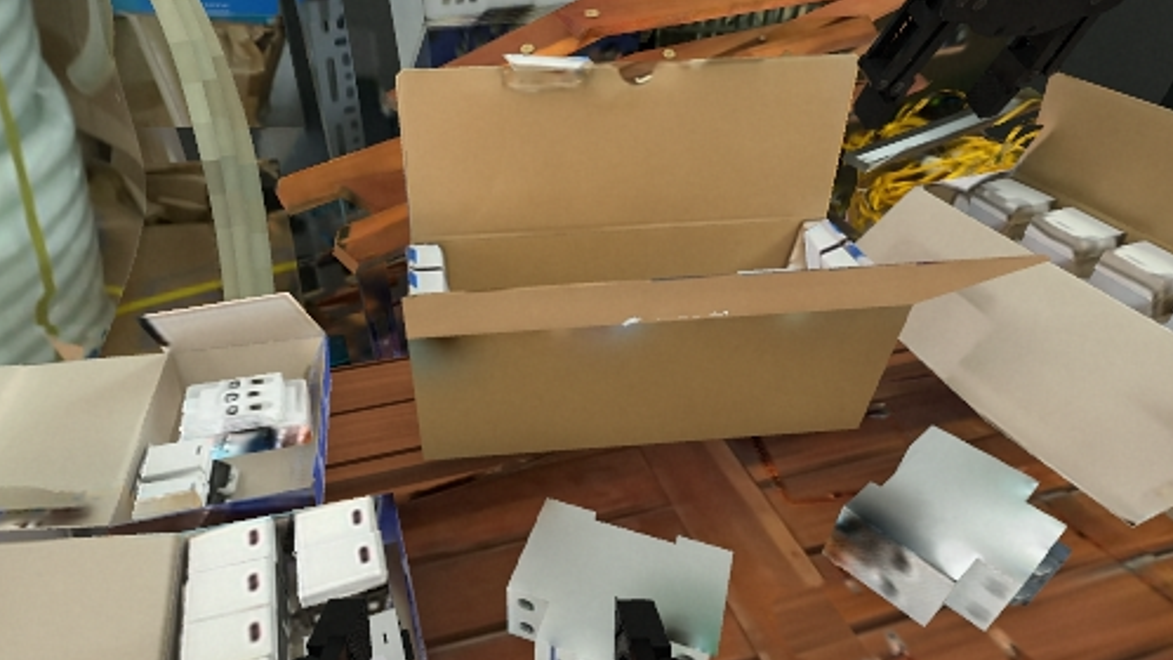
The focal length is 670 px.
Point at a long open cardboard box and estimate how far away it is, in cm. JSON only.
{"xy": [648, 314], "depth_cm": 33.4}
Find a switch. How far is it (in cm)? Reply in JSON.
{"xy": [227, 642], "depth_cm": 27.6}
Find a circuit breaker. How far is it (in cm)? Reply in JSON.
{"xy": [966, 496], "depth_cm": 33.5}
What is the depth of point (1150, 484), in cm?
32.6
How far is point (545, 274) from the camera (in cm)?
44.2
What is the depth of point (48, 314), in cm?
61.9
